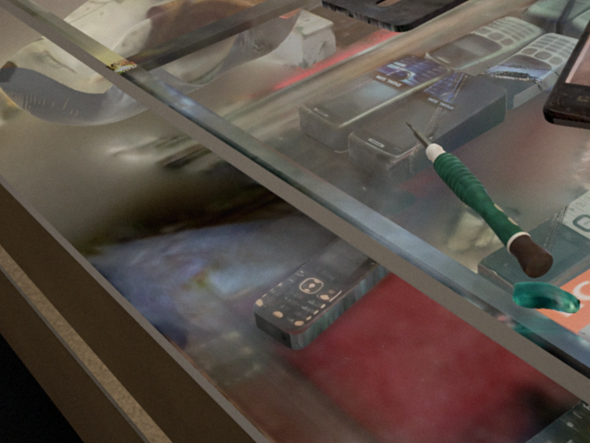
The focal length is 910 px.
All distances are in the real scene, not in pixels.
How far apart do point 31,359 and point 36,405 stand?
0.075 m

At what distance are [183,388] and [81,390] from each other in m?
0.435

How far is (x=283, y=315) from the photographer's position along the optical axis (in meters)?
0.565

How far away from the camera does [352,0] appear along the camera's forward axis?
1.848 ft

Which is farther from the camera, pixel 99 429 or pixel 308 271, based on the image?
pixel 99 429

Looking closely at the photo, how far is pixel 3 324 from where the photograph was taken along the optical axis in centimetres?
144.4

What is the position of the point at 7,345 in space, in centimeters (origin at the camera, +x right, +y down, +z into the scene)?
(-47.3, 20.5, 149.1)

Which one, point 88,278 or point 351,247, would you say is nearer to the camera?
point 351,247

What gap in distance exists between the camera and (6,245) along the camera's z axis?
3.620ft

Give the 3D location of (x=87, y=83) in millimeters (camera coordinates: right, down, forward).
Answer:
(-157, -104, 683)

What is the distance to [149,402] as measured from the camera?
2.811ft

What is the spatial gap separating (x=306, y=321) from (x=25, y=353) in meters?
0.939

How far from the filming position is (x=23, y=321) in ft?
4.144

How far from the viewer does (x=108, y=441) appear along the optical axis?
113.5 cm

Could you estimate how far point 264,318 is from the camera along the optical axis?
567 millimetres

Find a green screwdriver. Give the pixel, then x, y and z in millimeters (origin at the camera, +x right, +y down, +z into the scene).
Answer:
[475, 193], at (75, -12, 375)

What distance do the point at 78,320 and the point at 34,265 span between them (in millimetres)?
104

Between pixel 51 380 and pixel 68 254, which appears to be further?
pixel 51 380
